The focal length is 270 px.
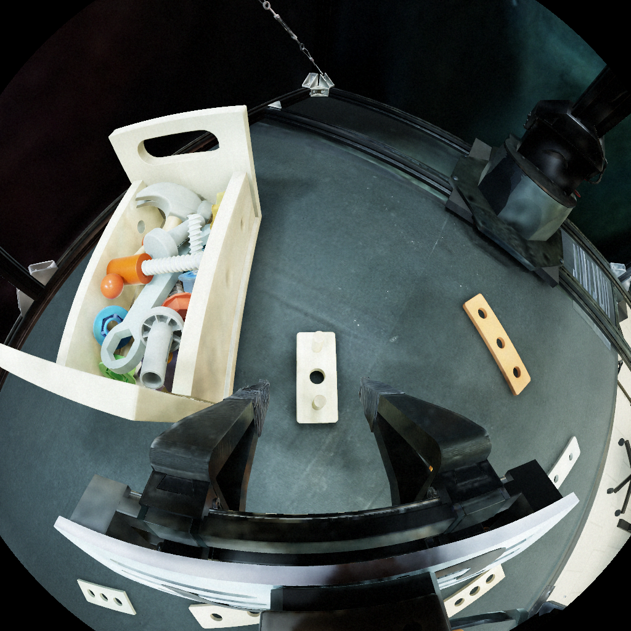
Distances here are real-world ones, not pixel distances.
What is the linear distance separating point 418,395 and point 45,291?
1.368 feet

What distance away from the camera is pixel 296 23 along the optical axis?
25.4 centimetres

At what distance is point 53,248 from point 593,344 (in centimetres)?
73.7

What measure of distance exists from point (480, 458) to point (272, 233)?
24.9 cm

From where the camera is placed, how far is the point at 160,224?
0.24 m

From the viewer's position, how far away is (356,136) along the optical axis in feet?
1.03

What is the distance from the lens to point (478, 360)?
0.22 metres

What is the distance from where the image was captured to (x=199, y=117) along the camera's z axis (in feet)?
0.46

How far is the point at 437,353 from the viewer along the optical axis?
0.22 meters

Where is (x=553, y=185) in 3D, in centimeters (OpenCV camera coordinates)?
(28.3, -15.4, 19.7)

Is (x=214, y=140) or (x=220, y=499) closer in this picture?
(x=220, y=499)

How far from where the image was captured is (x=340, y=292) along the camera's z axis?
0.23m

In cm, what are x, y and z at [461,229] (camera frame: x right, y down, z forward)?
(18.0, -10.6, 28.0)

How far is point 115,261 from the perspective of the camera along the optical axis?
0.16m

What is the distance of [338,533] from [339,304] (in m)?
0.19

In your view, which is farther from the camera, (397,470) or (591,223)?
(591,223)

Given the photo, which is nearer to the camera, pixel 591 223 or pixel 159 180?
pixel 159 180
